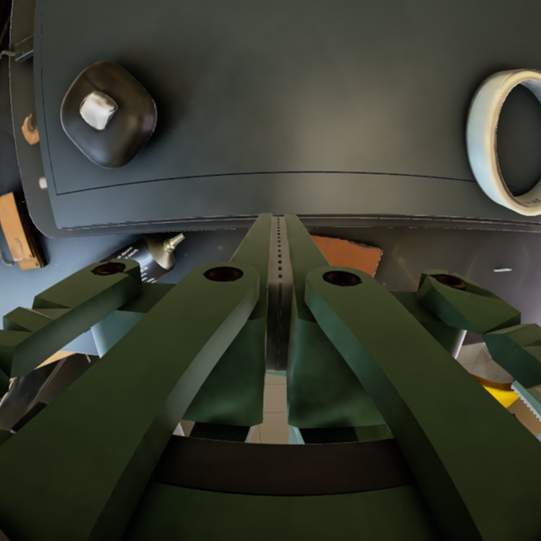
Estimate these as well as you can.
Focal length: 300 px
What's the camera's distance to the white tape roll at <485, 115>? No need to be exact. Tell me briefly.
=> Somewhere near 11 centimeters.
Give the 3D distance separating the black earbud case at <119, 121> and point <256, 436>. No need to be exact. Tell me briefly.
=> It's about 190 centimeters.
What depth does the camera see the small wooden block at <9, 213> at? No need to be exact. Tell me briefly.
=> Roughly 19 centimeters.
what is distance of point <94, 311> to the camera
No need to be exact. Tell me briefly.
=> The depth is 4 centimeters.
